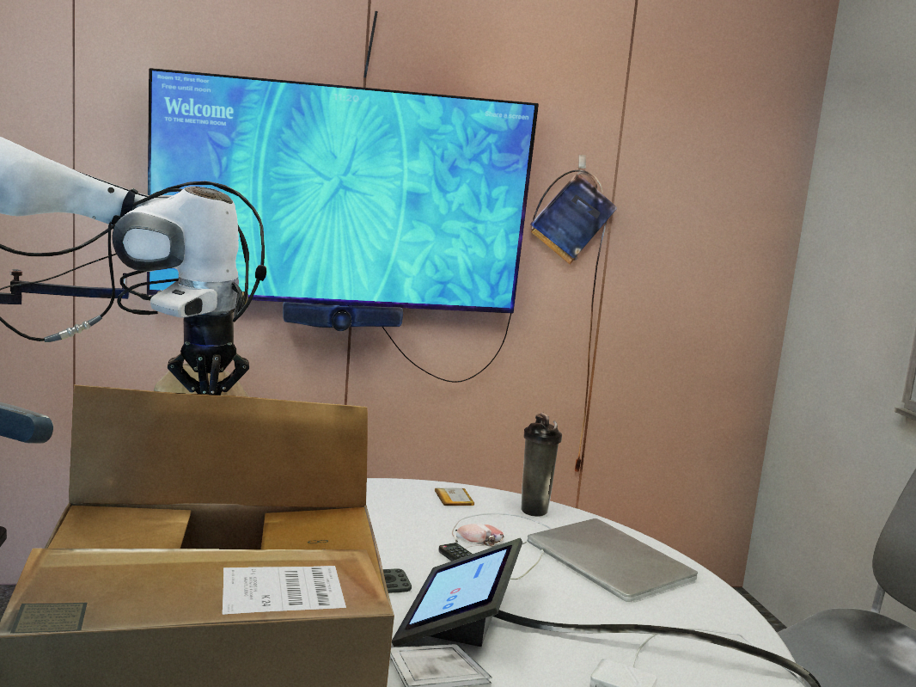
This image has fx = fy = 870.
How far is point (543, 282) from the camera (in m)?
3.049
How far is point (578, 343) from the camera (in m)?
3.117
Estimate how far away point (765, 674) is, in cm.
152.3
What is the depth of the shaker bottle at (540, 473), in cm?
212.9
